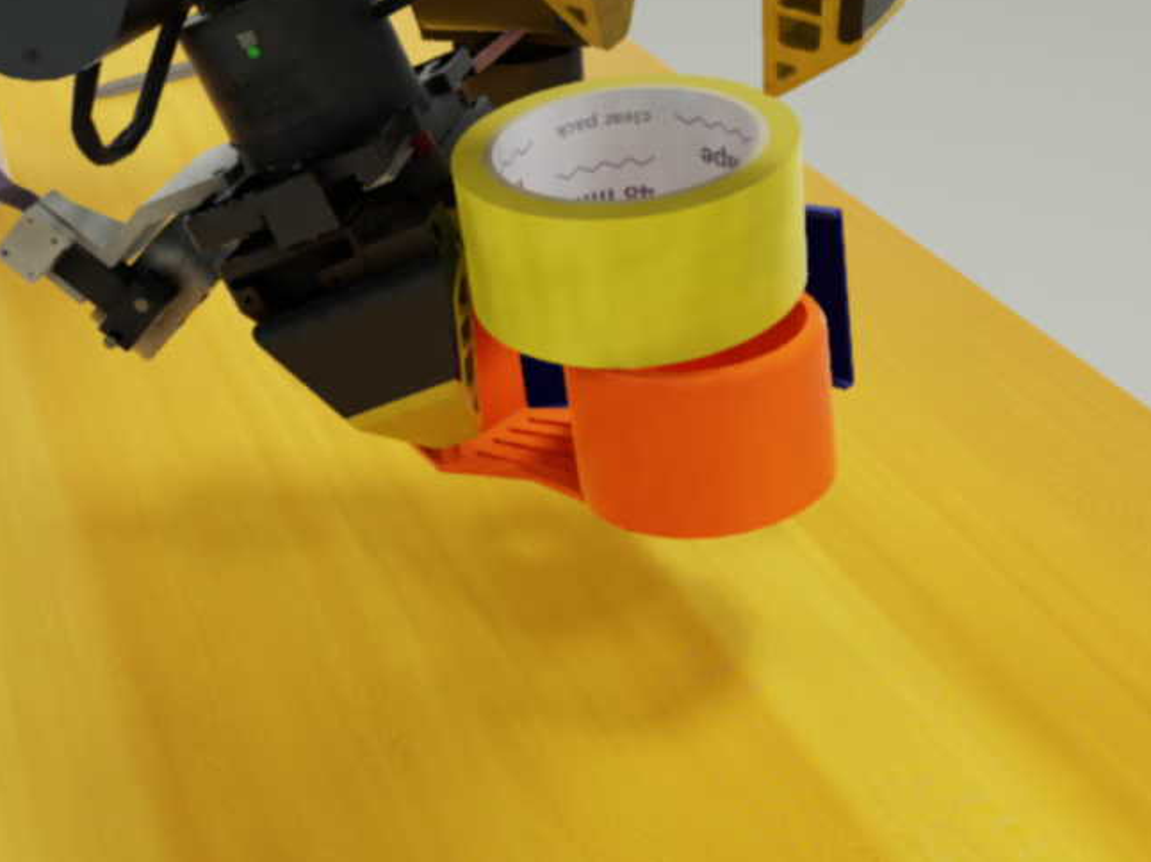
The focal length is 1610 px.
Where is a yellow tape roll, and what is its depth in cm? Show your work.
Pixel: (656, 252)
Opposite edges: (463, 240), (803, 202)
Size in pixels = sqrt((803 - 463)^2 + (240 - 202)^2) = 342 px
True size: about 9.4 cm
Distance = focal length * true size / size in pixels = 1610 * 9.4 / 342 = 44.3 cm
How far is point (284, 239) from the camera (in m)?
0.436
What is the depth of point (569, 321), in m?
0.430
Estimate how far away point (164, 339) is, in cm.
49.6
